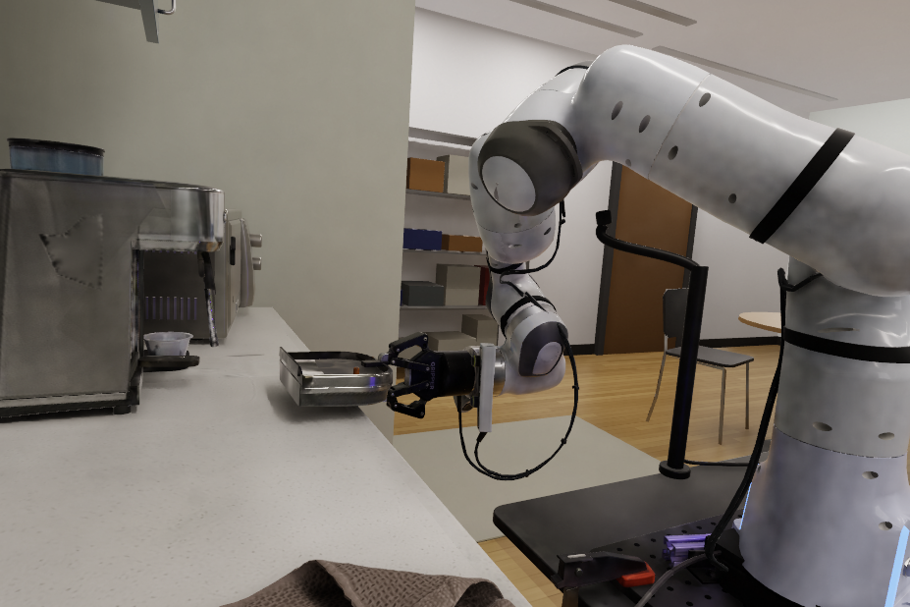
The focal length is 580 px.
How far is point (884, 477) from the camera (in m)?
0.495
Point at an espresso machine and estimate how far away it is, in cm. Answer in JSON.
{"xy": [55, 250], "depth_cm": 68.9}
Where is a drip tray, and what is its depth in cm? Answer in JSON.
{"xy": [368, 388], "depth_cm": 78.7}
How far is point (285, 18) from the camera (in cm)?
157.6
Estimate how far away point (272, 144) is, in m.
1.611
